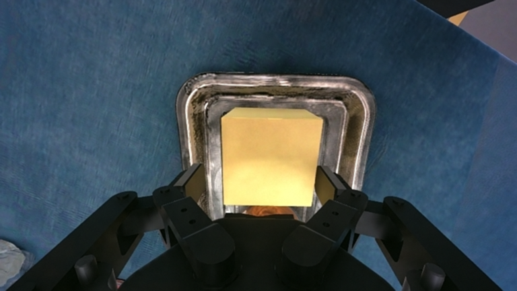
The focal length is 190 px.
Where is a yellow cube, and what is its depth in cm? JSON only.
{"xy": [276, 168], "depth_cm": 14.1}
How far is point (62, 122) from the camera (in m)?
0.21
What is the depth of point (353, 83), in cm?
16.9
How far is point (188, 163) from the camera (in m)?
0.20
